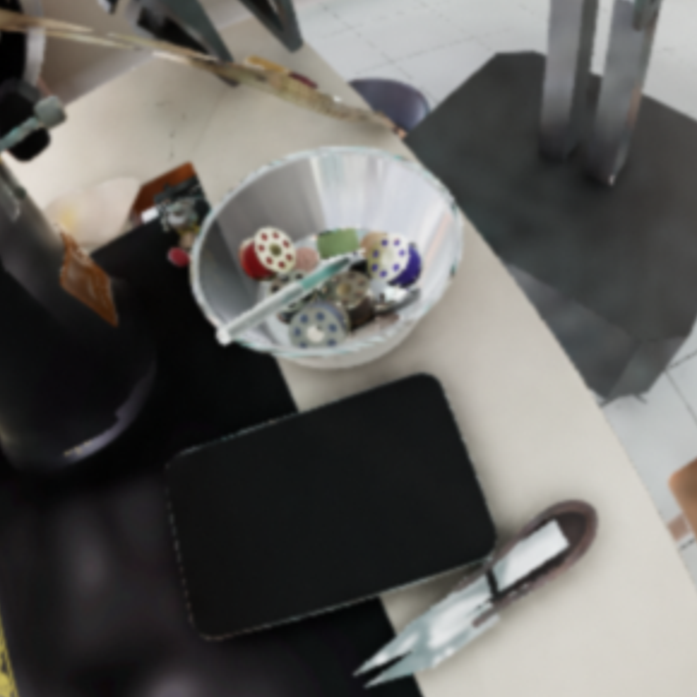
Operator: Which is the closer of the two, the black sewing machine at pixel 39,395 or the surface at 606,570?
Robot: The surface at 606,570.
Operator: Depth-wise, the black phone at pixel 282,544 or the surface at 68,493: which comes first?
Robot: The black phone at pixel 282,544.
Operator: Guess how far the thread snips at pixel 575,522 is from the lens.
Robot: 16.5 cm.
